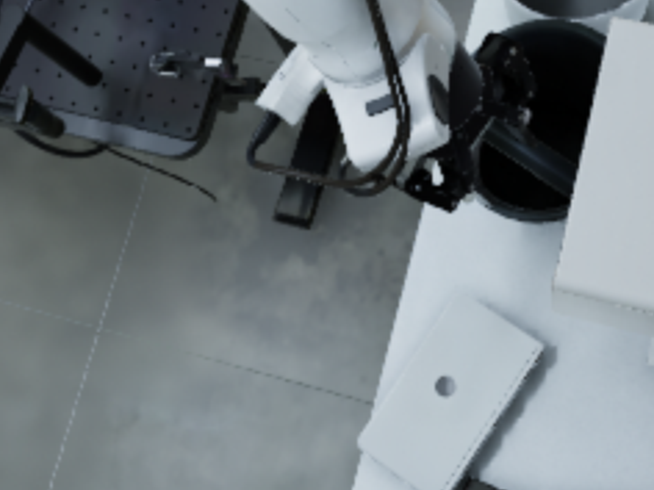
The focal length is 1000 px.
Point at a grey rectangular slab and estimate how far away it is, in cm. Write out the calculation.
Location: (428, 458)
Endpoints: (396, 473), (499, 318)
Size in the image = sqrt((499 - 396)**2 + (473 - 318)**2) = 186 px
True size ~ 17.2 cm
Depth = focal length * true size / size in the image = 1000 * 17.2 / 186 = 92.5 cm
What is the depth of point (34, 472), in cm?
188.4
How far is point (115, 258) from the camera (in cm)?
195.6
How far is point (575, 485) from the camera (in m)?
0.928
